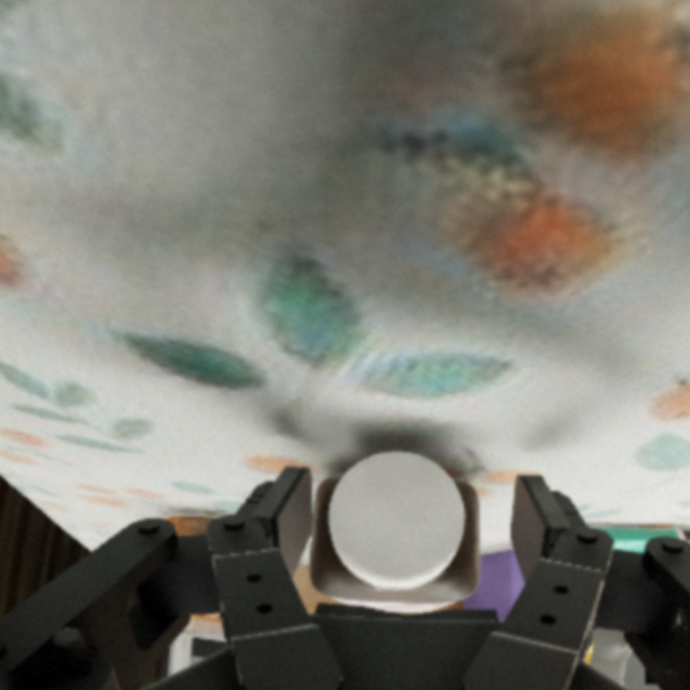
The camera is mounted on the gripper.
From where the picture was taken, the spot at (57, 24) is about 4.6 centimetres away.
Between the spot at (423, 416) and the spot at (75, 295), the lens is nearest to the spot at (75, 295).
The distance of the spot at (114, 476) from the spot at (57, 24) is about 21.0 centimetres.
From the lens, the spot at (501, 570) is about 31.6 centimetres away.
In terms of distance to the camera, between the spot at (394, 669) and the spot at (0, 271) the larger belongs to the spot at (0, 271).
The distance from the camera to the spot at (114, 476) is 22.1 centimetres.
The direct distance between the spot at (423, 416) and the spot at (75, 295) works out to 8.7 centimetres.
